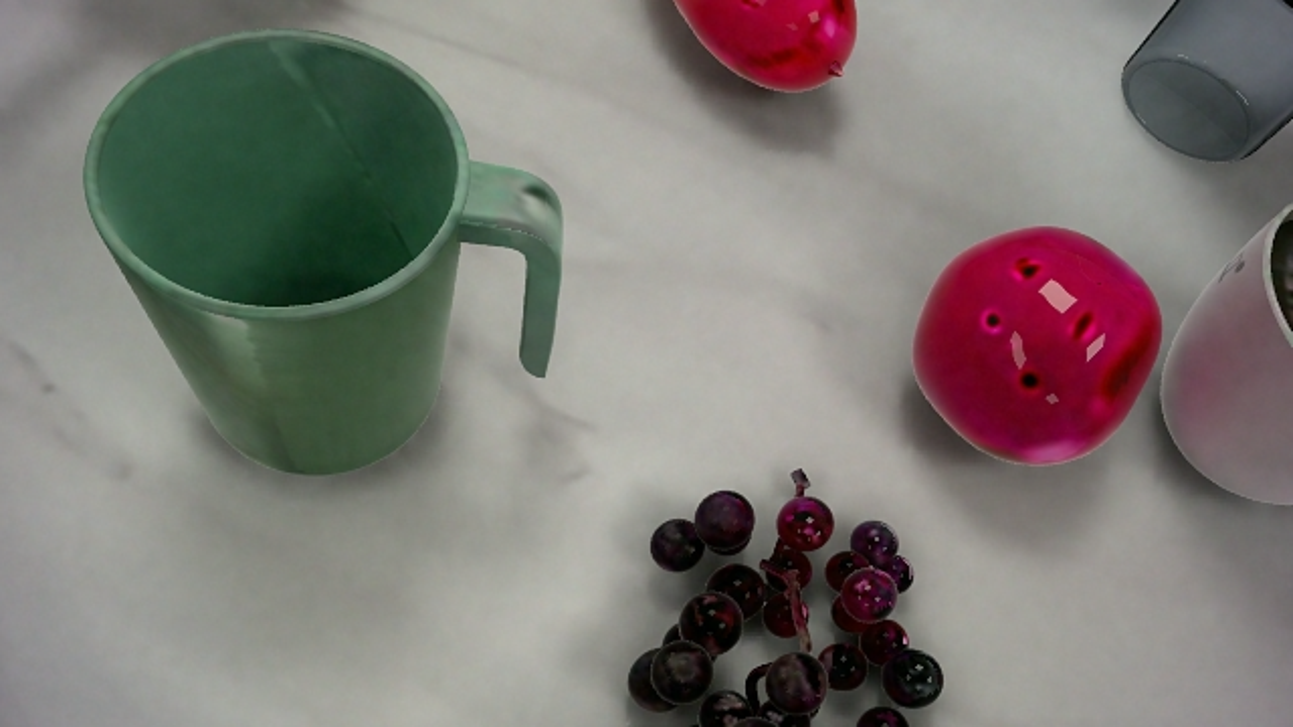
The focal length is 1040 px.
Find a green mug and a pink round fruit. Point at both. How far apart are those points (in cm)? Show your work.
Green mug: pixel (257, 158), depth ≈ 29.8 cm
Pink round fruit: pixel (1073, 330), depth ≈ 31.6 cm
Gap across the image ≈ 24.6 cm
Depth gap = 31.6 - 29.8 = 1.8 cm
Straight-line distance = √(gap across the image² + depth gap²) = √(24.6² + 1.8²) = 24.7 cm
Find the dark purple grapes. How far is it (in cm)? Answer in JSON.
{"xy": [861, 598], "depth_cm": 31.0}
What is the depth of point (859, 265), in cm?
40.7
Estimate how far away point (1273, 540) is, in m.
0.38
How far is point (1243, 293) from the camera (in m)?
0.33
